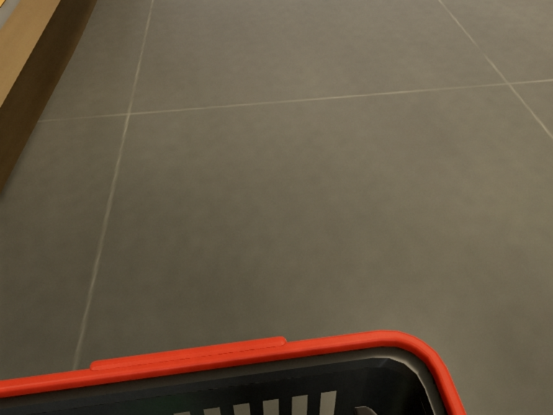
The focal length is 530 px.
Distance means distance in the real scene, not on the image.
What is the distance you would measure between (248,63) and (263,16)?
0.648 feet

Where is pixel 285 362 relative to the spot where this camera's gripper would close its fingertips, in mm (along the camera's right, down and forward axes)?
(3, 30, 160)

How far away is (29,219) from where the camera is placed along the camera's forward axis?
64.7 centimetres

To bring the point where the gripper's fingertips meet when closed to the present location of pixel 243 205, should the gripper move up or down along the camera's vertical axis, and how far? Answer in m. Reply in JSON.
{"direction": "up", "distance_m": 0.051}

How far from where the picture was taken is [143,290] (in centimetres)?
55.9

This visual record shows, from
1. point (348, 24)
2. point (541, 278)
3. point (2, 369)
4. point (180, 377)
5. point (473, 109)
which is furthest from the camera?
point (348, 24)

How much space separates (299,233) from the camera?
61.3cm

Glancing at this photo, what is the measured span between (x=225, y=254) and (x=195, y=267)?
0.120ft

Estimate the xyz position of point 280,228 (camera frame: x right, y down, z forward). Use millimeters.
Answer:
(5, 25, 619)

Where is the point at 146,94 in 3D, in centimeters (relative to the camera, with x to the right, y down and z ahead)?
(-20.9, -18.1, 85.6)

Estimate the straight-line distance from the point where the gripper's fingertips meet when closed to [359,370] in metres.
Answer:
0.171

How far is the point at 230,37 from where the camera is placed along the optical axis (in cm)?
100.0

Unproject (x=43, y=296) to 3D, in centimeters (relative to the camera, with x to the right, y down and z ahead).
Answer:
(-24.4, 9.3, 55.8)

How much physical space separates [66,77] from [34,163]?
243 millimetres

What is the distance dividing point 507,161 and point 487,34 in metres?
0.384

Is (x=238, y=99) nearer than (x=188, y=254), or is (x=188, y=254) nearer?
(x=188, y=254)

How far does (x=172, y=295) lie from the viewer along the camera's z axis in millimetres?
552

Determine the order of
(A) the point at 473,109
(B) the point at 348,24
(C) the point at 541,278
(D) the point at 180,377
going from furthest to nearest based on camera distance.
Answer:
(B) the point at 348,24, (A) the point at 473,109, (C) the point at 541,278, (D) the point at 180,377

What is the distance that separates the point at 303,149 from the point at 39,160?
0.364m

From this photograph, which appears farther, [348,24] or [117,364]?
[348,24]

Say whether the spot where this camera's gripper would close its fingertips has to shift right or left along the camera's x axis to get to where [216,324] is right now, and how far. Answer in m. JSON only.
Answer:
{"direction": "left", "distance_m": 0.061}

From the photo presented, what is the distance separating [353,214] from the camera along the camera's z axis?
0.632 m

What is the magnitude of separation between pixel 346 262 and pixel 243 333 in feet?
0.456

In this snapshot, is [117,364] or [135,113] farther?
[135,113]

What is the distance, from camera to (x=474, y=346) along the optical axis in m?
0.495

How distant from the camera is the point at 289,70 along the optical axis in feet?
2.943

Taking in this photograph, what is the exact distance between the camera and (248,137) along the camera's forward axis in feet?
2.483
